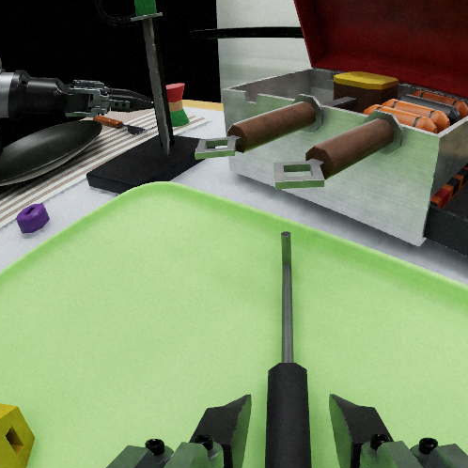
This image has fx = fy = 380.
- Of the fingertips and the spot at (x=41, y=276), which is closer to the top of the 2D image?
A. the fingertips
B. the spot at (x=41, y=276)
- B. the spot at (x=41, y=276)
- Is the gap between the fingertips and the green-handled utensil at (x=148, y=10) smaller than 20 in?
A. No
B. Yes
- B. Yes
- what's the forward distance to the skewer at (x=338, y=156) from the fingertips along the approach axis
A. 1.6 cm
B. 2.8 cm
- B. 2.8 cm
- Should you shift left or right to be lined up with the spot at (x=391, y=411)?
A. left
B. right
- B. right
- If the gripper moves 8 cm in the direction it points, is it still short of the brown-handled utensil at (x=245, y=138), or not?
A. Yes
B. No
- B. No
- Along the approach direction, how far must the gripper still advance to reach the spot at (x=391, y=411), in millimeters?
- 5 mm
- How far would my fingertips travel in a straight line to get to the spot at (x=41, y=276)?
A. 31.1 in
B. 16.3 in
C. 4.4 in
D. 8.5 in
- D. 8.5 in
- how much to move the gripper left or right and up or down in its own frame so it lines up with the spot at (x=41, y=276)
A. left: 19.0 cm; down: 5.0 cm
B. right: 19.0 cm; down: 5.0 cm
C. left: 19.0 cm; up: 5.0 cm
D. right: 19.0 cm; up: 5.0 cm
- C. left: 19.0 cm; up: 5.0 cm
